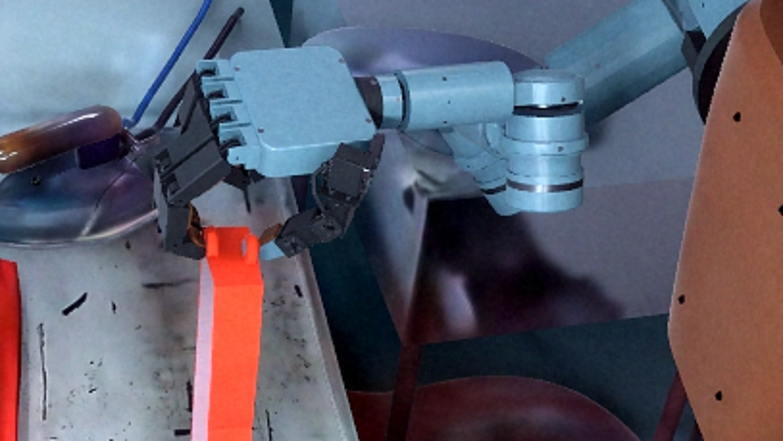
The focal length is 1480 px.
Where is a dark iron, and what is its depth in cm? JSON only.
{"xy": [114, 199], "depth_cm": 154.6}
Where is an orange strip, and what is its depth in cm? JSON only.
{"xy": [10, 403], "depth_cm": 133.4}
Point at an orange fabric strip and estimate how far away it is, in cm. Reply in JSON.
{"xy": [235, 320], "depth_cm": 110.0}
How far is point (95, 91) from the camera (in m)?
1.830
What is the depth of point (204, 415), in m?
1.275
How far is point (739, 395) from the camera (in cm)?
104.7
